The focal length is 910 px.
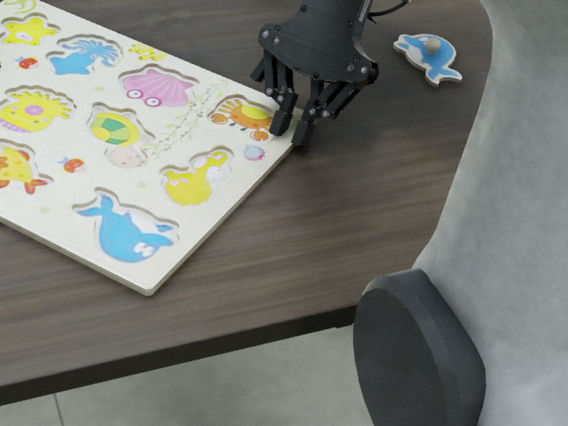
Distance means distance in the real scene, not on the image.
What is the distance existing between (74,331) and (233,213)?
0.143m

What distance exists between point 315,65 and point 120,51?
18.4 cm

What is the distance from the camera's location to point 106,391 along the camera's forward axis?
4.571 feet

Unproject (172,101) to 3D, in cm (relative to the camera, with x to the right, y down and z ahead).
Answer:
(-8.6, -8.6, 70.8)

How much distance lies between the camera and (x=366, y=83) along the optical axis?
2.189 feet

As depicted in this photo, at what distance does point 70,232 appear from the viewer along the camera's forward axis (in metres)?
0.588

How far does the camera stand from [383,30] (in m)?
0.820

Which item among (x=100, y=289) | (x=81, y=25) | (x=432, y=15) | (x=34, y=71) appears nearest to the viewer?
(x=100, y=289)

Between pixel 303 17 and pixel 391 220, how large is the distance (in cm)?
16.1

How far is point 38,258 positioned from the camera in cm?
57.7

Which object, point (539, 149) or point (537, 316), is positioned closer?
point (539, 149)

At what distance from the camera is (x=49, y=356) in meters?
0.523

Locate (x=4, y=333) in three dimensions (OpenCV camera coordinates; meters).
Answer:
(-0.162, 0.070, 0.532)

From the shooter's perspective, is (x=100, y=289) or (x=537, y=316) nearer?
(x=537, y=316)

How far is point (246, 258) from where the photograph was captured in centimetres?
59.5

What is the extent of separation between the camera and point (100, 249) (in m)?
0.584

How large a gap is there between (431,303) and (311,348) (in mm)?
1093

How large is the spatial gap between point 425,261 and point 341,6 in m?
0.269

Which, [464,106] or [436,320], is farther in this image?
[464,106]

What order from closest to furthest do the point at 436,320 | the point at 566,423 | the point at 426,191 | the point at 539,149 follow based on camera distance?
the point at 539,149
the point at 566,423
the point at 436,320
the point at 426,191

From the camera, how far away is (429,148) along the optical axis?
699 millimetres

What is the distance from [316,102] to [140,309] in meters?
0.213

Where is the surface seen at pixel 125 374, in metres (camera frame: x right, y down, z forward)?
(-0.093, 0.095, 0.537)
